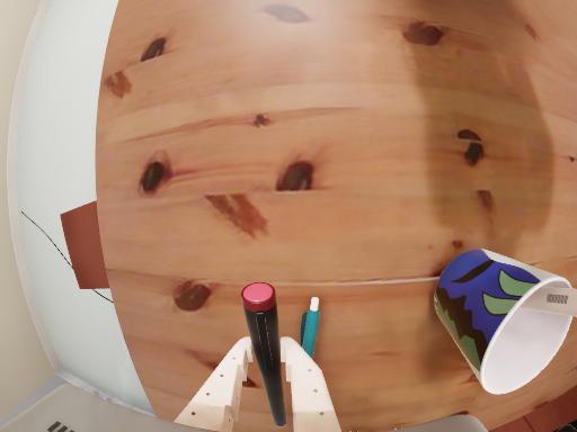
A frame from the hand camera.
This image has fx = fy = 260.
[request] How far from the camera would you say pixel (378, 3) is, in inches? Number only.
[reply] 6.3
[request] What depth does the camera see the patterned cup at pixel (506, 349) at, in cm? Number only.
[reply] 12.5
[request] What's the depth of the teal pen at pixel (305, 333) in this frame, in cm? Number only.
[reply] 19.8
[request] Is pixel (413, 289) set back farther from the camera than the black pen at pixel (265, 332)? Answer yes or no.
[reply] yes
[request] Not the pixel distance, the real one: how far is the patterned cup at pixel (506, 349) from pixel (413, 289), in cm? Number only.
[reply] 9.9
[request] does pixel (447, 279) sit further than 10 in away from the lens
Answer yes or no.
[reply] no
